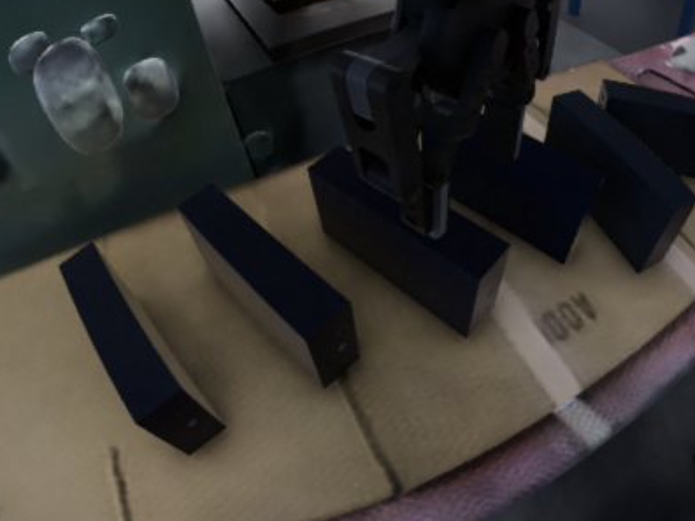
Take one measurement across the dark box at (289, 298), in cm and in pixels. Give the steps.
True size ≈ 16.9 cm
Endpoints: (189, 198), (354, 362)
Size in pixels = sqrt((354 - 189)^2 + (362 - 198)^2) = 233 px
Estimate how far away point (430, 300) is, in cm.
30.1
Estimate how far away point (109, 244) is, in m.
0.41
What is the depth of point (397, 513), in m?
0.22
